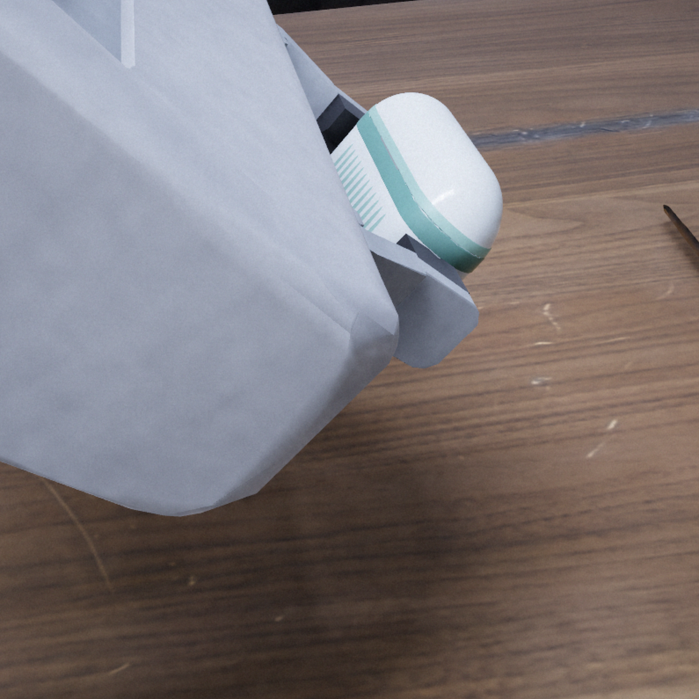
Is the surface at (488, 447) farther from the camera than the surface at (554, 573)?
Yes.
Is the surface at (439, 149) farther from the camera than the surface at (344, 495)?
No.
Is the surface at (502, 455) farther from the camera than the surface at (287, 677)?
Yes.
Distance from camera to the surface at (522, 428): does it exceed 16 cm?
Yes.
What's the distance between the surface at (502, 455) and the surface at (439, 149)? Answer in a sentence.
I'd say 17.3 cm.
